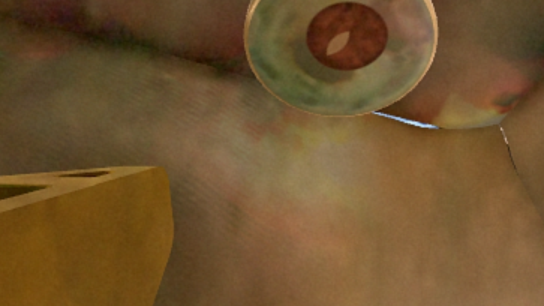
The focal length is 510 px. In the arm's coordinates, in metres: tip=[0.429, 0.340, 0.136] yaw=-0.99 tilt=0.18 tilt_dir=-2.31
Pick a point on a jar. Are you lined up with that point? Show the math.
Jar: pixel (355, 32)
Going straight down, the gripper lands at: (352, 49)
Error right in the image ≈ 0.001 m
Error up in the image ≈ 0.004 m
Image right, in the arm's axes = (cos(yaw), sin(yaw)) = (cos(-0.99), sin(-0.99)) = (0.549, -0.836)
Image up, in the arm's axes = (-sin(yaw), cos(yaw)) = (0.836, 0.549)
Move = error right × image right + error up × image up = 0.001 × (0.549, -0.836) + 0.004 × (0.836, 0.549) = (0.004, 0.001) m
Target = tip + move = (0.429, 0.340) + (0.004, 0.001) = (0.433, 0.341) m
Length of the move = √(0.004² + 0.001²) = 0.004 m
Lined up (within 0.02 m)? 0.004 < 0.02, so yes
